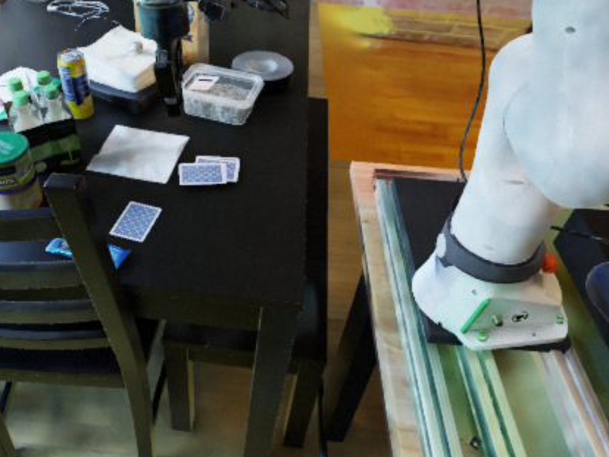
As seen in the photo, which lies farther from the camera: the blue playing card at (130, 227) or the black tray at (144, 97)? The black tray
Tell me the distance from the viewpoint to the white paper napkin at (127, 157). (Unit: centimetres) Round it. Spell it out. One hundred two centimetres
I want to know how far the blue playing cards at (187, 171) is from the camera. (Unit: centimetres) Round it. Spell it out. One hundred one centimetres
Which is closer to where the photo was taken from, the spot at (453, 141) or the spot at (590, 5)? The spot at (590, 5)
In this image, which is closer: the spot at (61, 431) or the spot at (340, 243)? The spot at (61, 431)
Using depth, how far is the blue playing card at (130, 227) from the white paper napkin at (127, 157)? (Unit: centimetres) Round it. Spell it out. Twenty centimetres
